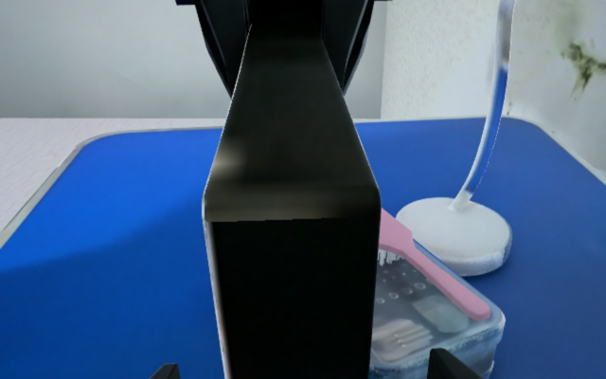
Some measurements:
Query: how about the pink plastic brush @ column 392, row 243, is it farther than 81cm from the camera
Result: no
Query: how about the white desk lamp @ column 459, row 243, is it farther than 20cm from the camera
Result: yes
Query: how about the surface at column 487, row 371, is it farther than 10cm from the camera
Result: yes
Query: how about the surface at column 337, row 347, is it farther than 15cm from the camera
Result: no
Query: how about the surface at column 239, row 21, is it farther than 33cm from the camera
Result: no
